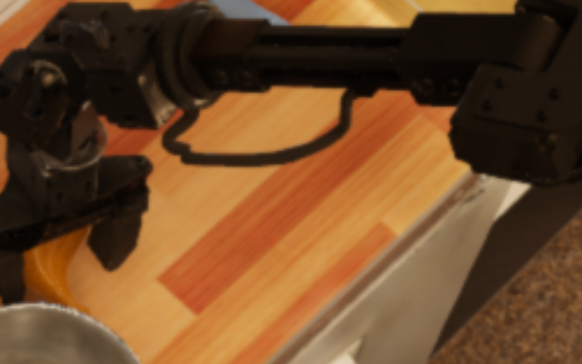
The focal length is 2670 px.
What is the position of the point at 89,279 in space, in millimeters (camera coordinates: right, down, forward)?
(-105, 51, 1392)

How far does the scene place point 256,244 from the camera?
1.42 meters

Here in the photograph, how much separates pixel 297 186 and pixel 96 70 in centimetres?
27.7

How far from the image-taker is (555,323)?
6.651 ft

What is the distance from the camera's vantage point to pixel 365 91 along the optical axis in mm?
1135

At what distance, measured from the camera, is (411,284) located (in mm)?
1500

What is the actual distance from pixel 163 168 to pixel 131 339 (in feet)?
0.34

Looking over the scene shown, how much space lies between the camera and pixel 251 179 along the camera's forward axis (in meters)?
1.44

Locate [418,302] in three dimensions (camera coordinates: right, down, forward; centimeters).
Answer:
(7.4, 7.0, 154.8)

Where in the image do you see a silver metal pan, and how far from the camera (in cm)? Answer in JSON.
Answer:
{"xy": [31, 332], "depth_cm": 133.4}

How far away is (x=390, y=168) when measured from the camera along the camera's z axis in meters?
1.46

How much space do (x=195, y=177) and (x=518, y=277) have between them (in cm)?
65.4

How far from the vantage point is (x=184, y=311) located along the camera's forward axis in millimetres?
1392

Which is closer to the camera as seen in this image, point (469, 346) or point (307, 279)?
point (307, 279)

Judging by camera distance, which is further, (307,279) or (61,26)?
(307,279)

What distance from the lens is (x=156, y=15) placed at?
119.9cm

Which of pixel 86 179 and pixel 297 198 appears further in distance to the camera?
pixel 297 198

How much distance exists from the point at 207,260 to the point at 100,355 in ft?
0.34
